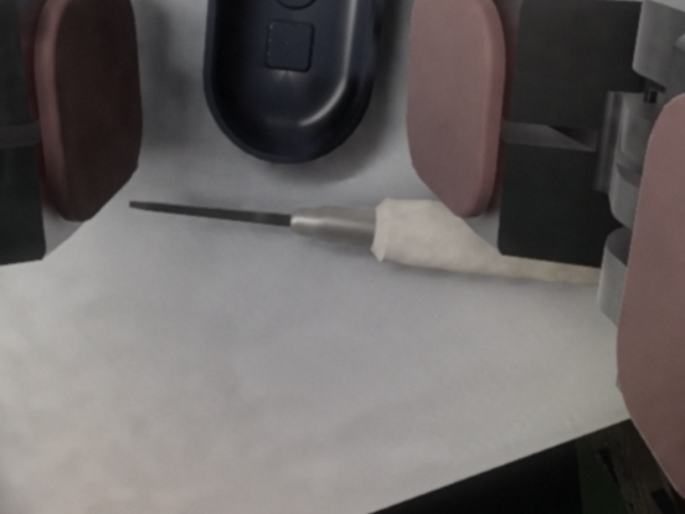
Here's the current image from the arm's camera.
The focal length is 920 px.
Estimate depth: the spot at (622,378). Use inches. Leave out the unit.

3.3

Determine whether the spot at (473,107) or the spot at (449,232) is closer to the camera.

spot at (473,107)

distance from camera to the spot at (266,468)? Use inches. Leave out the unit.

7.6

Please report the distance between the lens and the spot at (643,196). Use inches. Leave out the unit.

3.1

